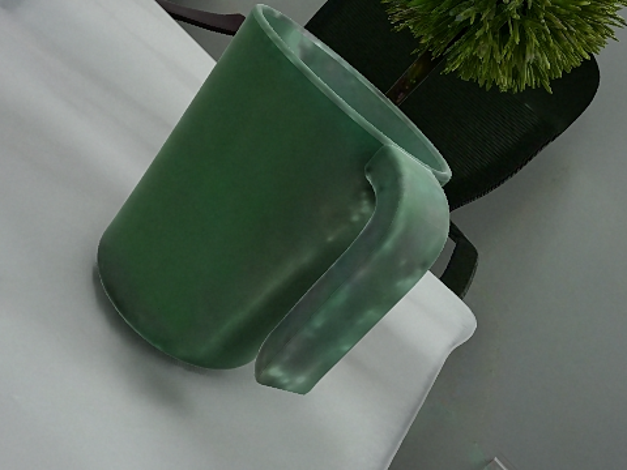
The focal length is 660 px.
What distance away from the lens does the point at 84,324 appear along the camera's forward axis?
8.59 inches

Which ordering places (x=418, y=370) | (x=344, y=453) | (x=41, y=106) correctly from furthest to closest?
(x=418, y=370)
(x=41, y=106)
(x=344, y=453)

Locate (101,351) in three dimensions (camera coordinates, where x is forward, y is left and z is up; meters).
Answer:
(0.214, 0.068, -0.038)

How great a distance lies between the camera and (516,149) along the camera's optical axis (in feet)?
3.467

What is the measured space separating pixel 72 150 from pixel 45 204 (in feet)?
0.175

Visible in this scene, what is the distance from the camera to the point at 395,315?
1.389 feet

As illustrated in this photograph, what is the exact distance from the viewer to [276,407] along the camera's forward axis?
0.841 ft

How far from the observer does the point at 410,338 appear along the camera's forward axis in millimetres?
411

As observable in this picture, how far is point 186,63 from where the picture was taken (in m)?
0.535

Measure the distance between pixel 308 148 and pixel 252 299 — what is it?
0.056 meters

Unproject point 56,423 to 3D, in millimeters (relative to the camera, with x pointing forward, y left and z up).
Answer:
(181, 70, -51)

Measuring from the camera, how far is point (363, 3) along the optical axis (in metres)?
1.139

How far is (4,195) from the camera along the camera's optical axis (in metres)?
0.242

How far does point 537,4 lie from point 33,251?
0.784 ft

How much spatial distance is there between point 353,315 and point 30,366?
0.306ft

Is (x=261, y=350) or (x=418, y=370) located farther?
(x=418, y=370)

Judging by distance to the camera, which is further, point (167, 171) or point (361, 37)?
point (361, 37)

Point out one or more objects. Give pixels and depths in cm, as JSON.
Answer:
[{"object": "potted plant", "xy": [478, 39], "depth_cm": 31.4}, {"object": "green mug", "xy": [254, 248], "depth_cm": 20.8}]
